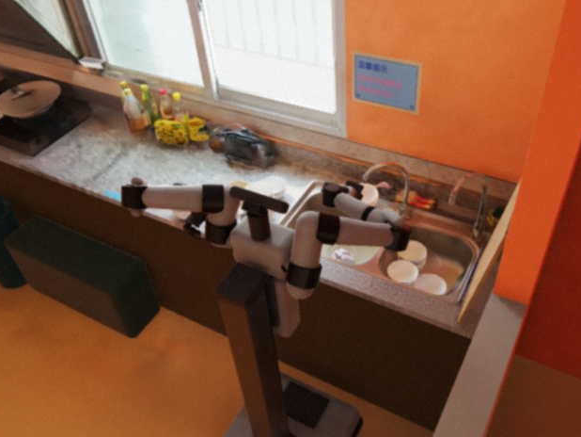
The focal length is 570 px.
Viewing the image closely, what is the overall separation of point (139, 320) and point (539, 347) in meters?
1.99

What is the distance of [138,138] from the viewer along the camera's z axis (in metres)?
2.89

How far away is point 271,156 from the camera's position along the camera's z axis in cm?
263.9

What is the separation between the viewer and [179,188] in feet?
5.38

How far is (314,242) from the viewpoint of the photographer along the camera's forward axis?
155.8 cm

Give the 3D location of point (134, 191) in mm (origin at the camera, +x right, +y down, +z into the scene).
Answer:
(-446, -77, 1626)

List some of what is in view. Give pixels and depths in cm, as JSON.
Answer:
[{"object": "wooden cutting board", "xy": [499, 238], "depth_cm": 167.3}, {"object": "black plastic bag", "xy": [234, 137], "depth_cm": 260.2}, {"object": "covered pan", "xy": [40, 97], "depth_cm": 305.8}, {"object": "bottle", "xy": [133, 108], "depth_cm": 278.8}, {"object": "yellow spotted package", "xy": [175, 133], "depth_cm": 279.0}]

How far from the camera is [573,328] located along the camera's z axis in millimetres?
2477

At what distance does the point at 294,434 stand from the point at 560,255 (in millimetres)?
1303

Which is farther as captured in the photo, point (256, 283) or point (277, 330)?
point (277, 330)

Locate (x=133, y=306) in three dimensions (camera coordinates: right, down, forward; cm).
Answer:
(-80.1, 44.9, 289.9)

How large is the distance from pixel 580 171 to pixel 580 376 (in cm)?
114.9

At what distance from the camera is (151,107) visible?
2.87 m

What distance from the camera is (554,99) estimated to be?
121.5 centimetres

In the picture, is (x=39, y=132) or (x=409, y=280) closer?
(x=409, y=280)

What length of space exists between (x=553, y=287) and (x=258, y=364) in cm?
136.7

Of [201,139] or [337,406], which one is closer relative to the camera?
[337,406]

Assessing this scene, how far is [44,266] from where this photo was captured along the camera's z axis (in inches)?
116.53
